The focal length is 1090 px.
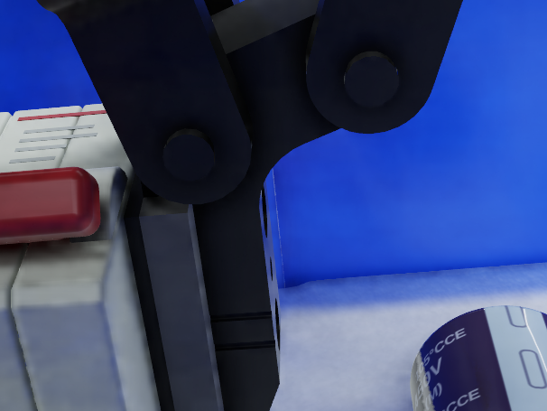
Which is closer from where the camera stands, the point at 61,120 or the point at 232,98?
the point at 232,98

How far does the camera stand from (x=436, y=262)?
24.0 cm

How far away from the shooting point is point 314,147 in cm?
22.6

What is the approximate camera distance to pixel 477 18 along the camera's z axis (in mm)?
213

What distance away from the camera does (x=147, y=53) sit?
0.332 ft

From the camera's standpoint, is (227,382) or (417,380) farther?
(417,380)

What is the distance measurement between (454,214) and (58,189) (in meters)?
0.146

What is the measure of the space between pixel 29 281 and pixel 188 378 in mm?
27

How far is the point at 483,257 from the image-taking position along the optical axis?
239mm

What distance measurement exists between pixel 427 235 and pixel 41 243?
14.1 centimetres

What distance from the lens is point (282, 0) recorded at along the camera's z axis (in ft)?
0.368

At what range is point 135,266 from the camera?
0.373 feet

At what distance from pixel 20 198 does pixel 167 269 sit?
2.0cm

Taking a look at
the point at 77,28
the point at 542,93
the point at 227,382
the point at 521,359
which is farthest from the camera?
the point at 542,93

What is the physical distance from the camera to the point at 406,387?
214 millimetres

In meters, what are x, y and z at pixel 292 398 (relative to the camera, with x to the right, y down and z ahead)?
(0.004, 0.038, 0.214)

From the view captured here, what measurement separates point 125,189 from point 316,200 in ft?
0.391

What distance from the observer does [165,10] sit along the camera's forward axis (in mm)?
99

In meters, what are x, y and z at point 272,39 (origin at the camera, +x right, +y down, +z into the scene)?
(0.000, -0.016, 0.105)

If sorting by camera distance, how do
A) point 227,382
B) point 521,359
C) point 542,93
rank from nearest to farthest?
point 227,382, point 521,359, point 542,93

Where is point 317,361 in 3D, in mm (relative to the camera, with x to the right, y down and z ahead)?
(9, 32, 224)

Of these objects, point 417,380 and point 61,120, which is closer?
point 61,120
